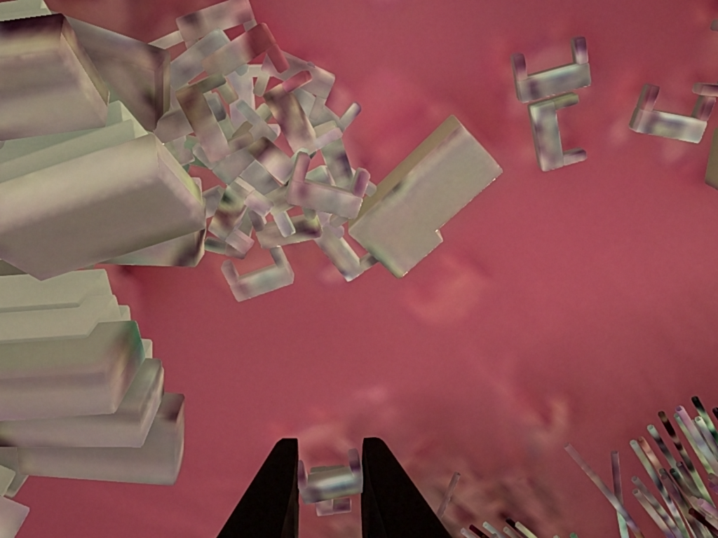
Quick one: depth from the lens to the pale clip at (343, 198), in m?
~0.093 m.

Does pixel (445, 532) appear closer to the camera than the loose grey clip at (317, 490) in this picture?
Yes.

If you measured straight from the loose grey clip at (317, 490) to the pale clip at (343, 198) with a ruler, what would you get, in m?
~0.049 m.

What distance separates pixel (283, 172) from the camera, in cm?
~9.3 cm.

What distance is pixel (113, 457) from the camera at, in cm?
~8.2 cm.

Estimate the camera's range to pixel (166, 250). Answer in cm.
~8.5 cm.

